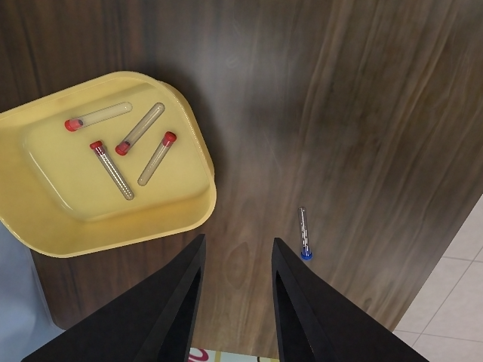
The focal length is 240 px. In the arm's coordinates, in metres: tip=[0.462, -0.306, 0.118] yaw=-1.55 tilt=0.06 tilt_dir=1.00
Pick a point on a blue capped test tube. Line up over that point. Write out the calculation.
Blue capped test tube: at (306, 252)
Going straight down, the gripper lands at: (250, 140)
Gap right in the image ≈ 0.086 m
Gap up in the image ≈ -0.147 m
Image right, in the arm's axes = (cos(yaw), sin(yaw)) = (cos(-1.55), sin(-1.55)) = (0.021, -1.000)
Image up, in the arm's axes = (-sin(yaw), cos(yaw)) = (1.000, 0.021)
Move = gap right × image right + gap up × image up = 0.086 × (0.021, -1.000) + (-0.147) × (1.000, 0.021) = (-0.145, -0.089) m
New position = tip + move = (0.462, -0.306) + (-0.145, -0.089) = (0.317, -0.395) m
Length of the move = √((-0.145)² + (-0.089)²) = 0.170 m
Already lined up (within 0.02 m)? 0.170 ≥ 0.02, so no
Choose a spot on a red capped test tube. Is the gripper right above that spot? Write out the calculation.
Red capped test tube: at (115, 111)
Going straight down, the gripper lands at: (250, 140)
Gap right in the image ≈ -0.148 m
Gap up in the image ≈ 0.025 m
Image right, in the arm's axes = (cos(yaw), sin(yaw)) = (cos(-1.55), sin(-1.55)) = (0.021, -1.000)
Image up, in the arm's axes = (-sin(yaw), cos(yaw)) = (1.000, 0.021)
Move = gap right × image right + gap up × image up = -0.148 × (0.021, -1.000) + 0.025 × (1.000, 0.021) = (0.022, 0.149) m
New position = tip + move = (0.462, -0.306) + (0.022, 0.149) = (0.484, -0.157) m
Length of the move = √(0.022² + 0.149²) = 0.151 m
Lined up (within 0.02 m)? 0.151 ≥ 0.02, so no
